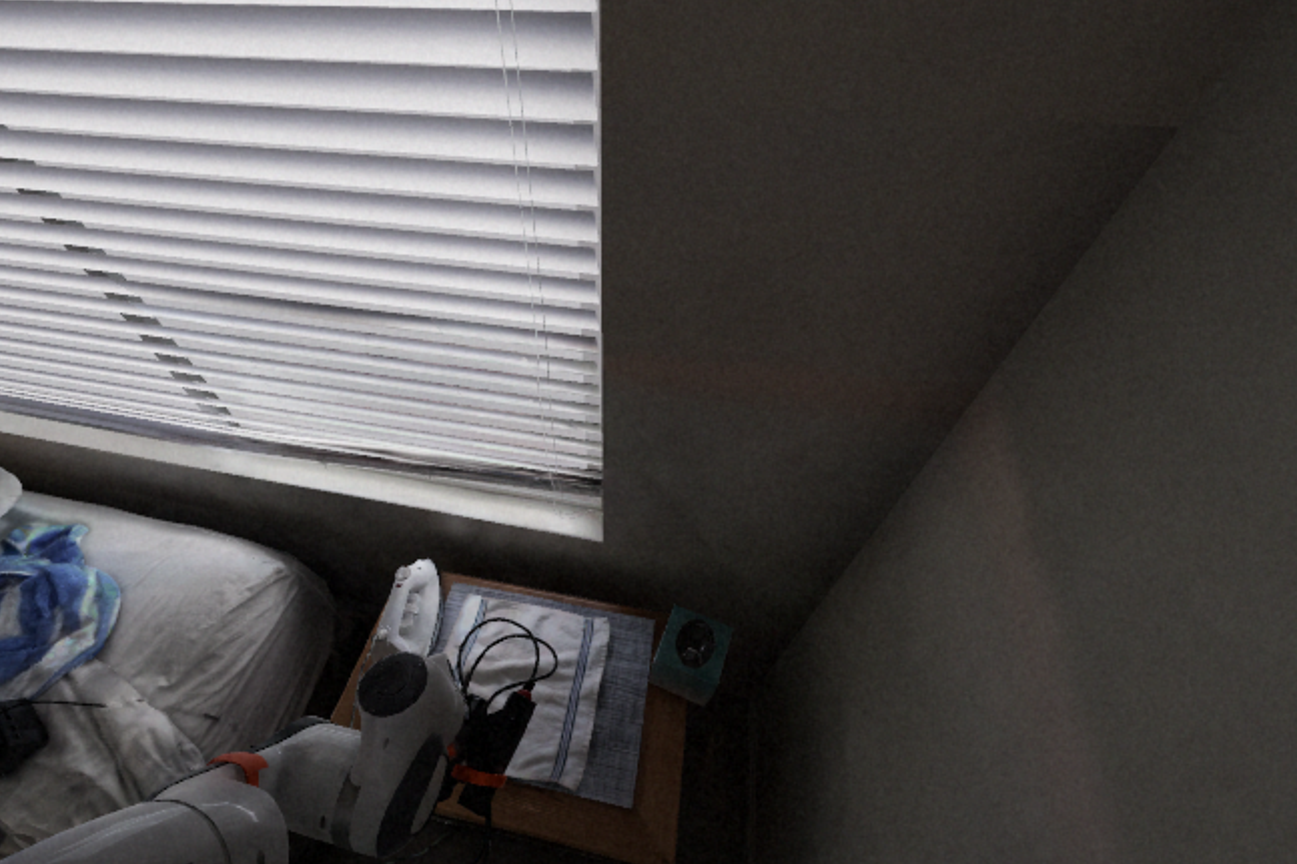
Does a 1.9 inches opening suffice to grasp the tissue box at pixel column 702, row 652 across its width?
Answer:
No
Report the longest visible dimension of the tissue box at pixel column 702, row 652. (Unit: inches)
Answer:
6.1
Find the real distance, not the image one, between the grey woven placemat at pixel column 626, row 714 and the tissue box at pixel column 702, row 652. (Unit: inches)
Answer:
7.6
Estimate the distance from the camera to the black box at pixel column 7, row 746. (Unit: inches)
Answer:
34.1
